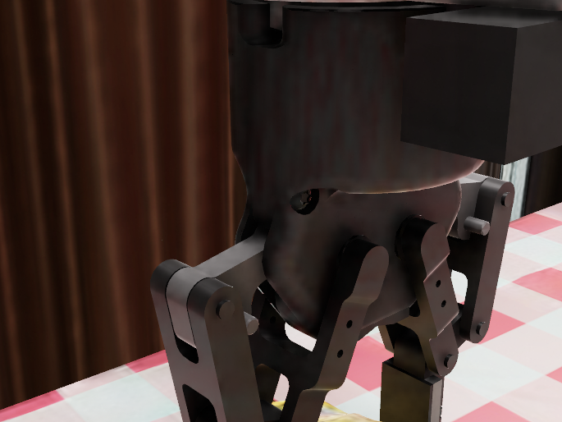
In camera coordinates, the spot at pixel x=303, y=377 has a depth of 23.5 centimetres.
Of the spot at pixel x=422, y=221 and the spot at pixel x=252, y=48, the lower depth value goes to the spot at pixel x=252, y=48.
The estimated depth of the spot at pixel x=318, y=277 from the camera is 23.0 centimetres.
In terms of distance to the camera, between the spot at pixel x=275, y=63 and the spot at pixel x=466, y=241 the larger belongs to the spot at pixel x=466, y=241.
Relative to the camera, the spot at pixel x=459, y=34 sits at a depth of 15.6 centimetres.
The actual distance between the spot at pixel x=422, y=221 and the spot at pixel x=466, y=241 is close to 5.1 centimetres.
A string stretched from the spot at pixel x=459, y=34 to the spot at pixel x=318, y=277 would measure 9.3 centimetres.
